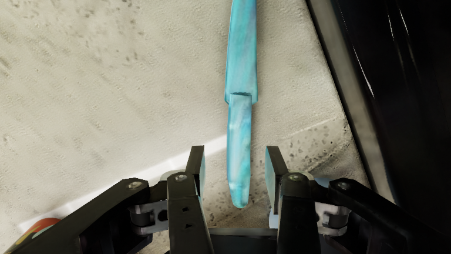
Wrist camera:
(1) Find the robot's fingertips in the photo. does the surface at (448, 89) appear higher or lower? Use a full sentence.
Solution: The surface at (448, 89) is higher in the photo.
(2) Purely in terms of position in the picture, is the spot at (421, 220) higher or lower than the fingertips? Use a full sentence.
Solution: The spot at (421, 220) is lower in the picture.
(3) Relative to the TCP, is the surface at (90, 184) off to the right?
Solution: No
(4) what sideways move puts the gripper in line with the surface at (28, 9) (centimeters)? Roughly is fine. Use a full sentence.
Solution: Taken left-right from the claw, the surface at (28, 9) is located 15 centimeters left.
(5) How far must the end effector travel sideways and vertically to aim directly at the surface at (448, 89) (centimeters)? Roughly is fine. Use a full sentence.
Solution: The sideways and vertical offset from the gripper's axis to the surface at (448, 89) is 13 centimeters right and 4 centimeters up.
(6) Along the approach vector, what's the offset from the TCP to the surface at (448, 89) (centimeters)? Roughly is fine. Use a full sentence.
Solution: For the fingertips to be even with the surface at (448, 89), the arm must advance 2 centimeters.
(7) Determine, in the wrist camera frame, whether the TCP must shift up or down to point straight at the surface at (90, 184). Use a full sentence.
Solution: To face the surface at (90, 184) head-on, the arm should shift in its camera frame down.
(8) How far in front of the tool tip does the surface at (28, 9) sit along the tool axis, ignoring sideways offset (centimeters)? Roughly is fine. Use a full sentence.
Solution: Along the gripper's pointing direction, the surface at (28, 9) lies ahead of the fingertips by 7 centimeters.
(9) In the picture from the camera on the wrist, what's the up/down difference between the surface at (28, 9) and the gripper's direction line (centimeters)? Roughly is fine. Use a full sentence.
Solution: In the gripper's frame, the surface at (28, 9)'s up/down displacement from the approach line is 9 centimeters up.
